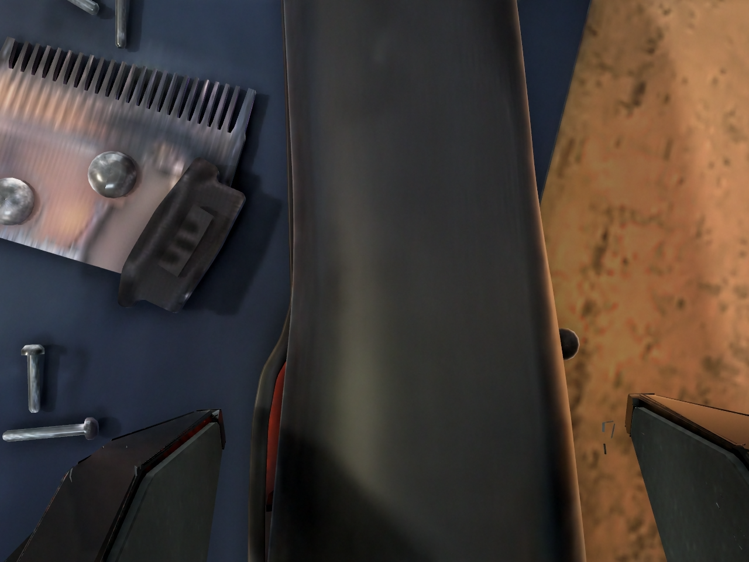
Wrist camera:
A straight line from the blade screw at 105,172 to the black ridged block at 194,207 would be two centimetres long.
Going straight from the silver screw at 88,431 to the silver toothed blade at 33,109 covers six centimetres.
